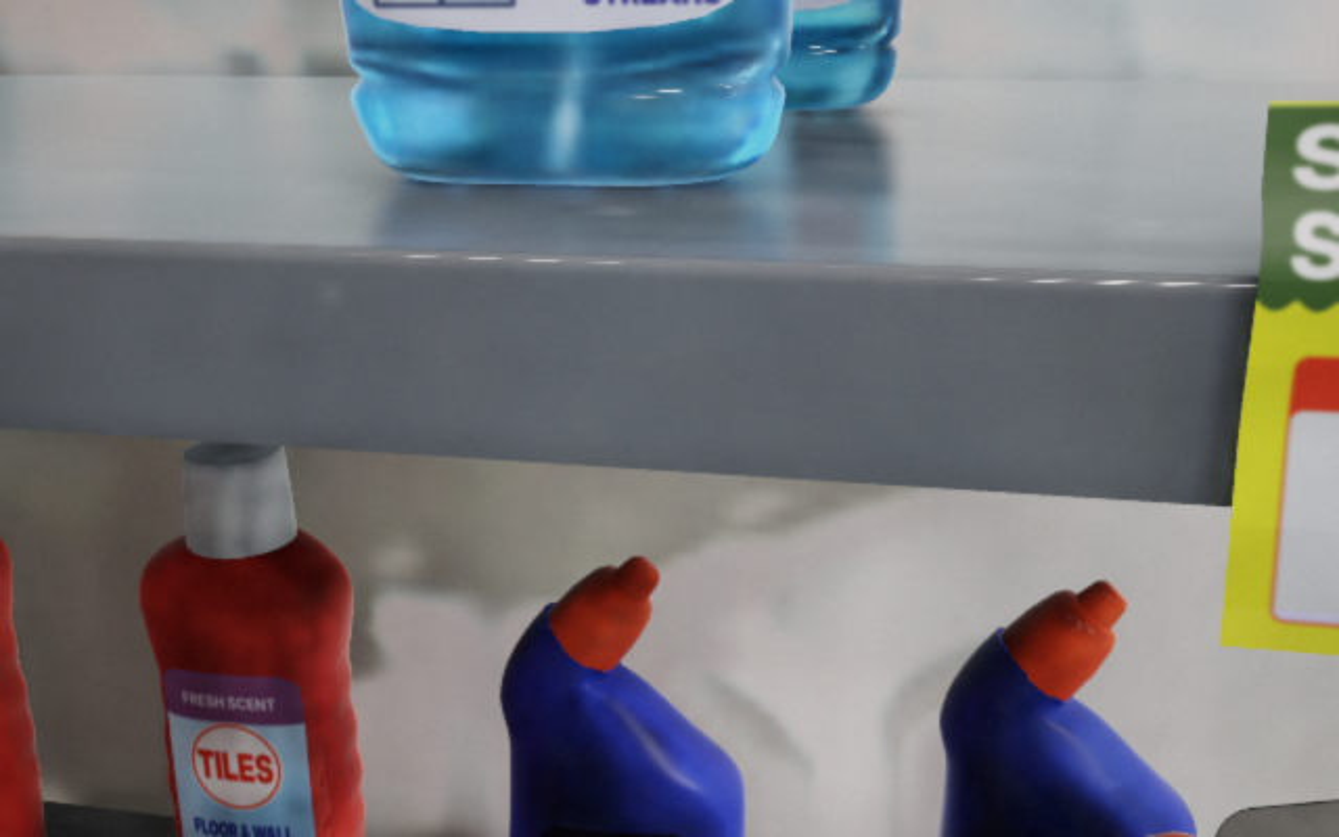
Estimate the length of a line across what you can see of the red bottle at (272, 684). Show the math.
Physical span: about 7.2 cm
Endpoints: (161, 691), (351, 680)
Span in pixels = sqrt((351 - 161)^2 + (691 - 680)^2) = 190 px
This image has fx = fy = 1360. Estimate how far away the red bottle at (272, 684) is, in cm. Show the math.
Depth = focal length * physical span / span in pixels = 1360 * 7.2 / 190 = 51.5 cm
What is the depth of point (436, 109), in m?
0.251
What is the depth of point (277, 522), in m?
0.513
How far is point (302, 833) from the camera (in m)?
0.536
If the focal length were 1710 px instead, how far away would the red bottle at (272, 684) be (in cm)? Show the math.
Depth = focal length * physical span / span in pixels = 1710 * 7.2 / 190 = 64.8 cm
